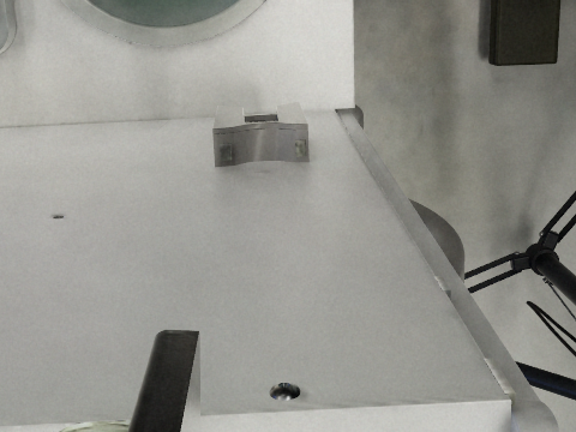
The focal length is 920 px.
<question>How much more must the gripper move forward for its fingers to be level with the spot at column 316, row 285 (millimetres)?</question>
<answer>approx. 106 millimeters</answer>
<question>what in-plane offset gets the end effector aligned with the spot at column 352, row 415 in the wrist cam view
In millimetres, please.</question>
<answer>left: 11 millimeters, then down: 29 millimeters</answer>
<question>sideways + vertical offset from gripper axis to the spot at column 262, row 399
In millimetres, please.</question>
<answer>left: 31 millimeters, then down: 28 millimeters</answer>
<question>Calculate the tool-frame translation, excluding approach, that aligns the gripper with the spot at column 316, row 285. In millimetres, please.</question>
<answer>left: 16 millimeters, then down: 30 millimeters</answer>
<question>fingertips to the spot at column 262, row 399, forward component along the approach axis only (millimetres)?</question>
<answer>approx. 33 millimeters</answer>
